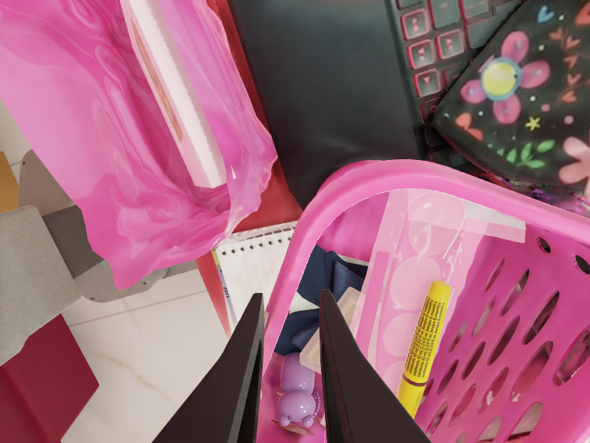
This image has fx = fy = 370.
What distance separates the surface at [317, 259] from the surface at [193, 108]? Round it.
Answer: 15 centimetres.
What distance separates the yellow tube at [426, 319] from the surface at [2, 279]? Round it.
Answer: 52 centimetres.
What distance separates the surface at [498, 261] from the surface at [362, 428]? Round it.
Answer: 23 centimetres.
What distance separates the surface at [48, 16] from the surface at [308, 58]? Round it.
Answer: 16 centimetres.
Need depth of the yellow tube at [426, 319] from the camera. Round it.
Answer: 24 centimetres.
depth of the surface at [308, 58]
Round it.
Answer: 25 centimetres.
